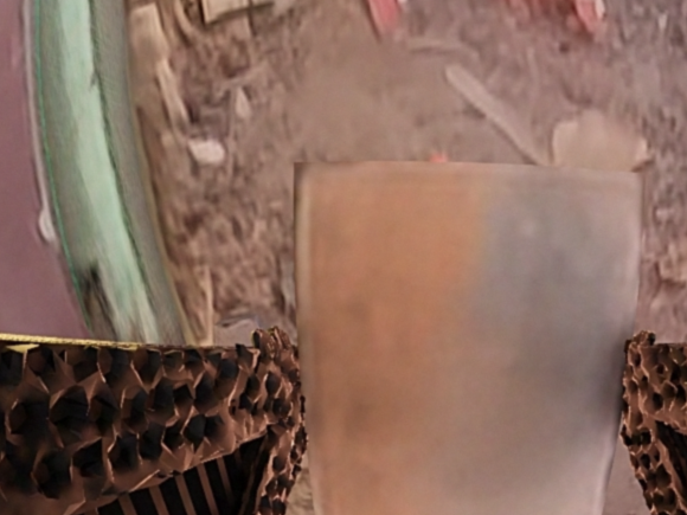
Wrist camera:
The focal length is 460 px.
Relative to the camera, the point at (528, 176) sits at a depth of 2.8 in.
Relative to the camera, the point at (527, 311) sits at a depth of 2.9 in.
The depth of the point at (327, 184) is 3.0 in.
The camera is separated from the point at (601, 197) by 2.7 in.
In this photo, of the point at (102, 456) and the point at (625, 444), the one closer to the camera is the point at (102, 456).
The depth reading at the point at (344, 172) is 3.0 in.
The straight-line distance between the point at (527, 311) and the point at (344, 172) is 1.5 in.
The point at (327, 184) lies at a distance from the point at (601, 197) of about 1.8 in.
